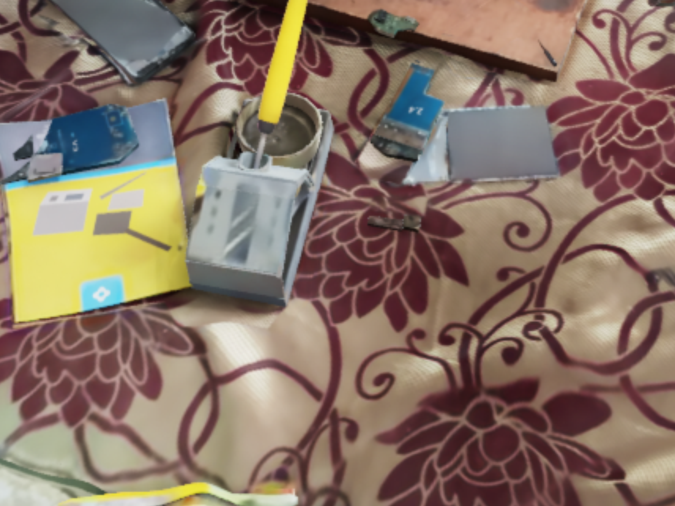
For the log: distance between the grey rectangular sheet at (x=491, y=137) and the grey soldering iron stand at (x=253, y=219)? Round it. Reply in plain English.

The straight-line distance between the grey rectangular sheet at (x=491, y=137) and the grey soldering iron stand at (x=253, y=219) is 9 inches.

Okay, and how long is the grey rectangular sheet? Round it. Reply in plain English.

The span of the grey rectangular sheet along its longest direction is 4 inches.

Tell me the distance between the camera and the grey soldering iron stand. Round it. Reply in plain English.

Relative to the camera, the grey soldering iron stand sits at a depth of 43 inches.

